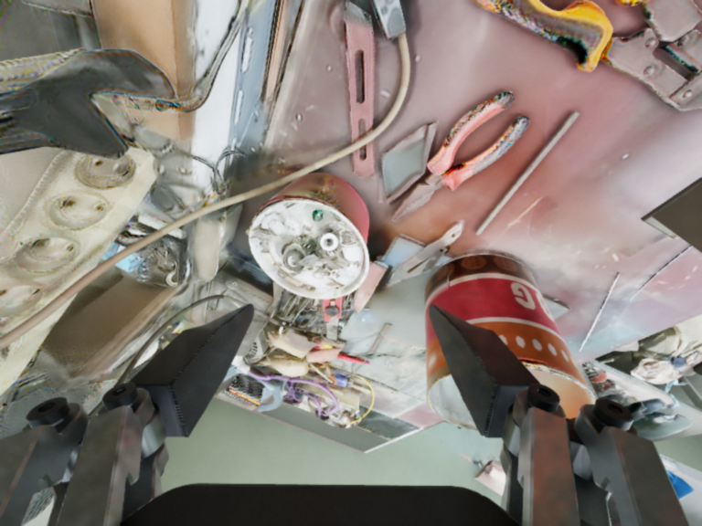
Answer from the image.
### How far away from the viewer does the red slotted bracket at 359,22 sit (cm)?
Its depth is about 22.0 cm.

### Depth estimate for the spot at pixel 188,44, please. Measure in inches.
Estimated at 6.7 in.

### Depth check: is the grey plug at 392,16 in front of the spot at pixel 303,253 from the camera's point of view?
yes

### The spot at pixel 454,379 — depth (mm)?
Somewhere near 98 mm.

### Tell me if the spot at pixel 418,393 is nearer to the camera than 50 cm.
no

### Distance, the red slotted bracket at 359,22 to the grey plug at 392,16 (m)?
Just about 0.030 m.

